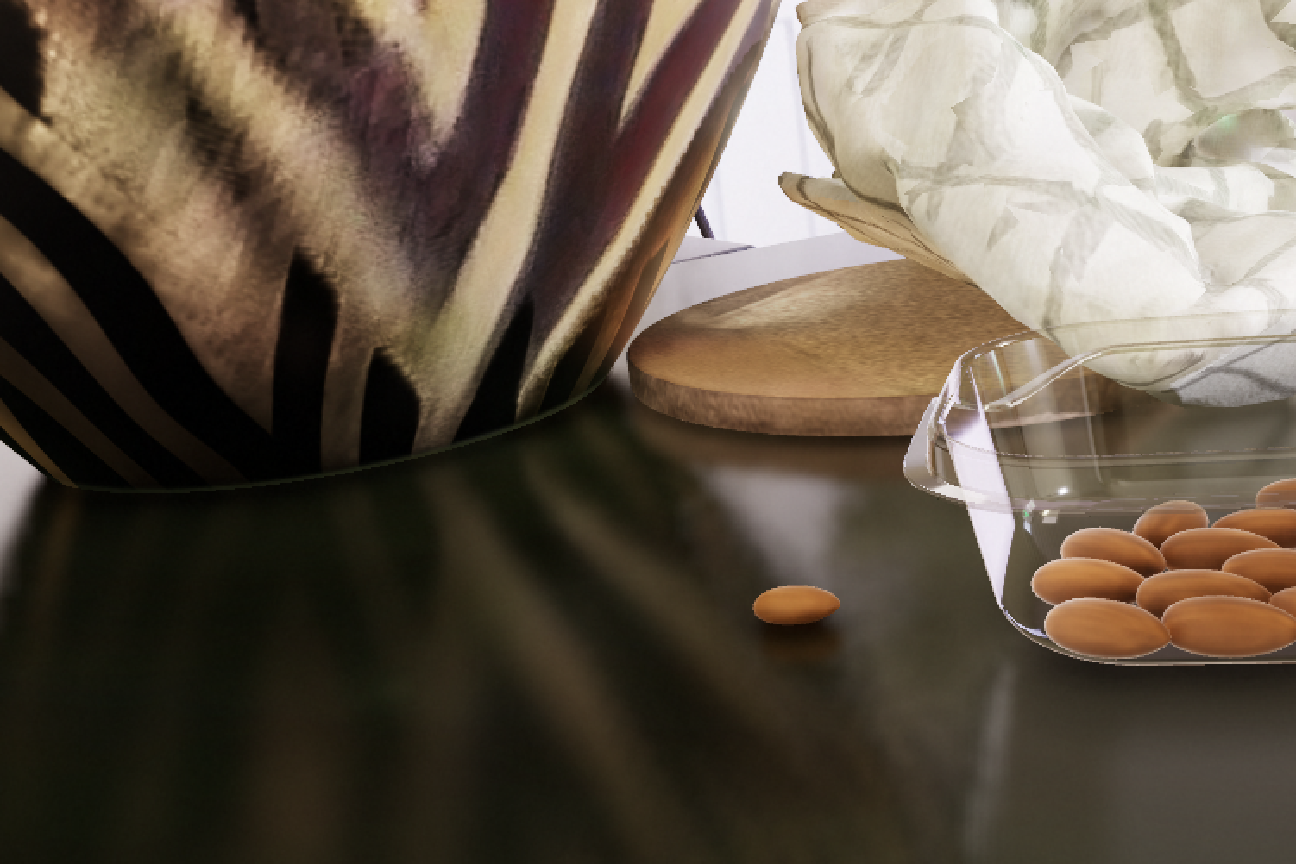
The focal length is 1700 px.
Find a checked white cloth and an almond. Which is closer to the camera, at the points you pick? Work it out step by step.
Checked white cloth: pixel (1182, 178), depth ≈ 42.2 cm
Almond: pixel (779, 611), depth ≈ 27.7 cm
Comparison: 27.7 < 42.2
Answer: almond
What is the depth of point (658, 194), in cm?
41.6
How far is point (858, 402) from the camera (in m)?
0.384
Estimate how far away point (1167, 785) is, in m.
0.213
